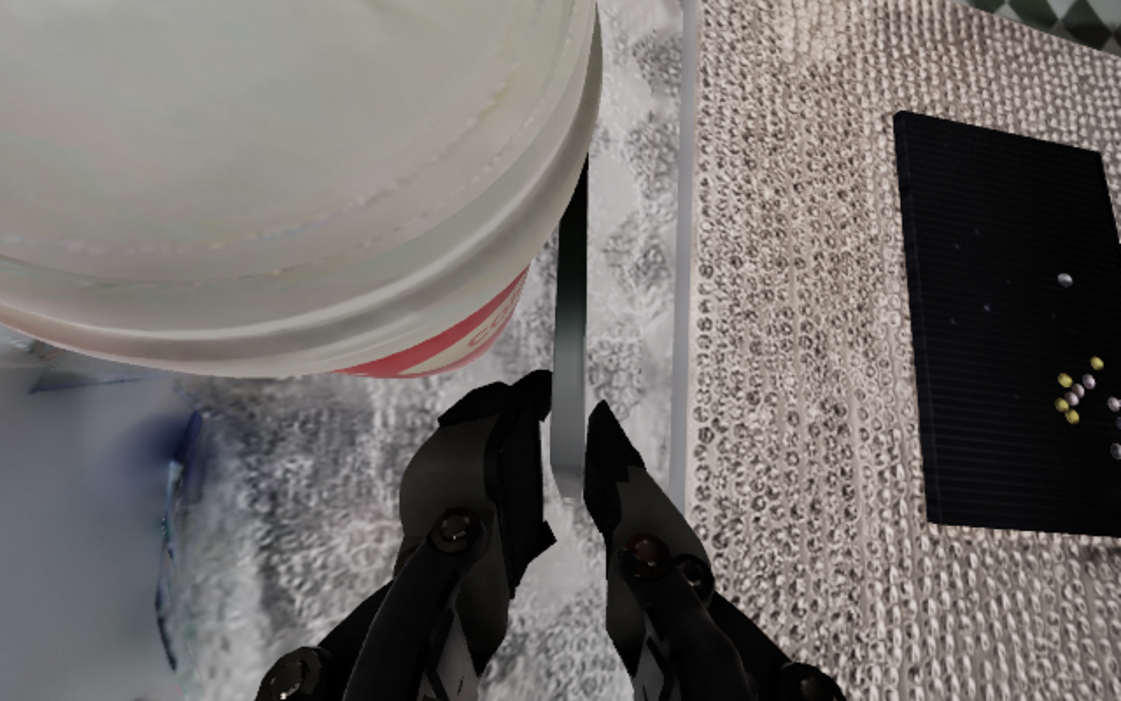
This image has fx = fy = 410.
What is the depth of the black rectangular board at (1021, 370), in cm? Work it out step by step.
True size: about 17.8 cm
Edges: (1001, 131), (1036, 532)
Size in pixels = sqrt((1036 - 1001)^2 + (532 - 131)^2) = 403 px
Depth = focal length * true size / size in pixels = 410 * 17.8 / 403 = 18.1 cm
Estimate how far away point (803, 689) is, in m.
0.07
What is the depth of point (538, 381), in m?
0.10
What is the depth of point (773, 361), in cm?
16.0
